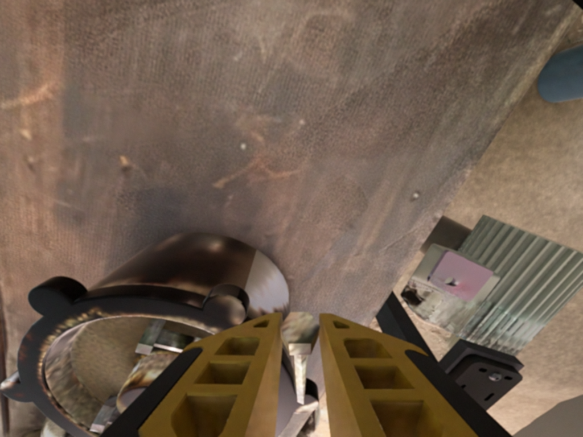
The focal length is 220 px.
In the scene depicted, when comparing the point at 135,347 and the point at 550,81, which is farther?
the point at 550,81

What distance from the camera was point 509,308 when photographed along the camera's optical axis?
600 mm

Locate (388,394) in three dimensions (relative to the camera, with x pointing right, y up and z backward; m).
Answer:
(0.020, -0.037, -0.046)

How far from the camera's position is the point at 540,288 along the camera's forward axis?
566 mm

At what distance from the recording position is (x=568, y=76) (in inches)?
33.32

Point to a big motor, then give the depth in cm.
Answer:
[475, 300], 55.7 cm

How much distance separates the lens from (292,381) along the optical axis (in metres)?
0.145

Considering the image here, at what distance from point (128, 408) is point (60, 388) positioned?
0.641 ft

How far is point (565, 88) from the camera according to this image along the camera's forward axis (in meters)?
0.874

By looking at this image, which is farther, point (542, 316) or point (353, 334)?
point (542, 316)

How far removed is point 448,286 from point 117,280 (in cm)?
56.2

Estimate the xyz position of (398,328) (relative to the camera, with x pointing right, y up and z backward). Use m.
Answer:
(0.184, -0.189, -0.374)

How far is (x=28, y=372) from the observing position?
142 mm

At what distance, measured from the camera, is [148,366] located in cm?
14.7

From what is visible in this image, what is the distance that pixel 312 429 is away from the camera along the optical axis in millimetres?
1250

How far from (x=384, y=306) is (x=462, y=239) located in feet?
1.923

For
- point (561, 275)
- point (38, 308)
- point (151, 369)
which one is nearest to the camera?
point (38, 308)

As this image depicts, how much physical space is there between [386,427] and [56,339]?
0.614ft
